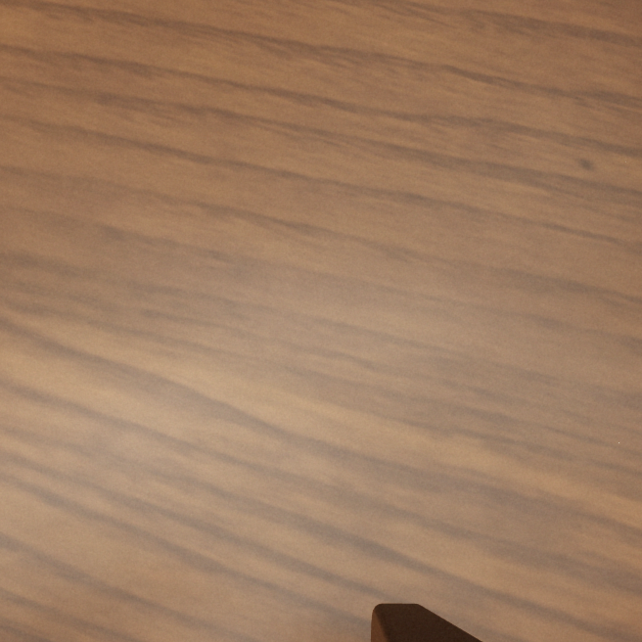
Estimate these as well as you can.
(1) Judge whether the point at (180, 51) lies more than 9 cm away from the camera. Answer yes or no.
Solution: Yes
(2) If I'm looking through this camera, how far away is the point at (621, 66) in centimeters? Round it.
Solution: About 23 cm
(3) Find out if the point at (41, 481) is farther than 30 cm from the camera
Answer yes or no.
Solution: No
